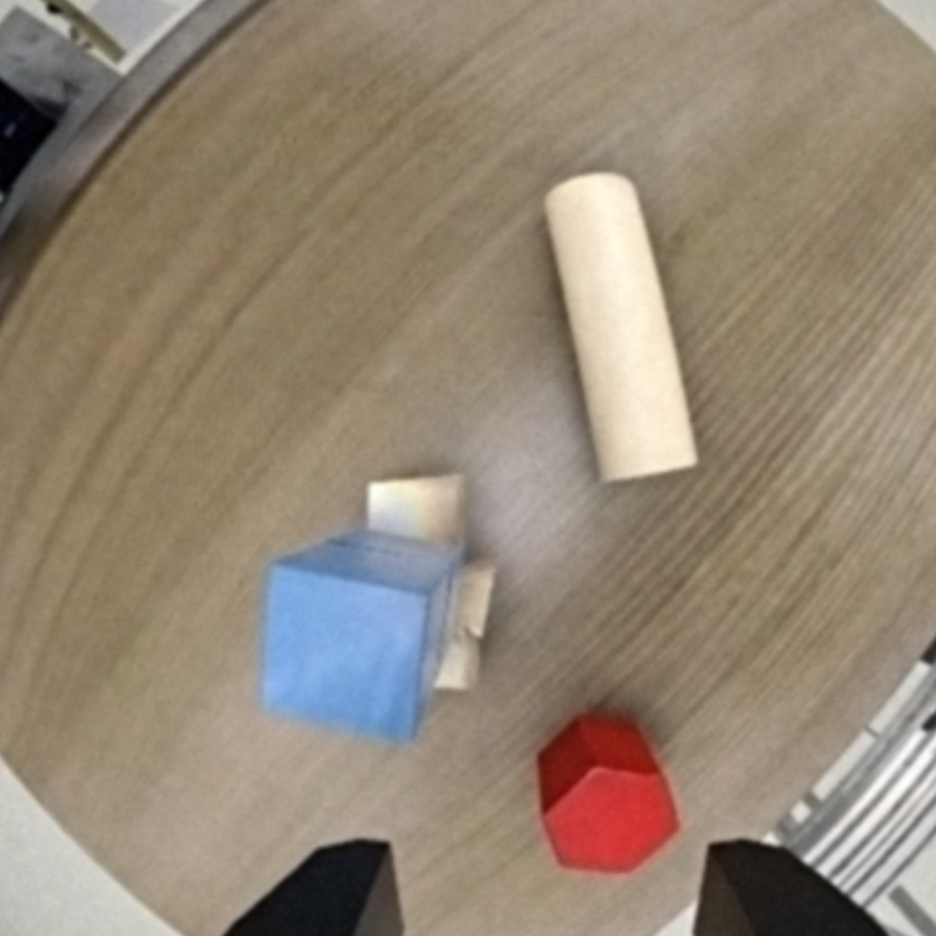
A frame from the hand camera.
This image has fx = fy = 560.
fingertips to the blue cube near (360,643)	2.2 in
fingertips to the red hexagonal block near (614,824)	3.1 in
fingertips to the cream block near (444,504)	4.1 in
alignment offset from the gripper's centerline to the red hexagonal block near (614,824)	right by 0.8 in, down by 1.3 in
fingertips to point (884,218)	10.4 in
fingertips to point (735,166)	9.4 in
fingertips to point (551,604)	4.5 in
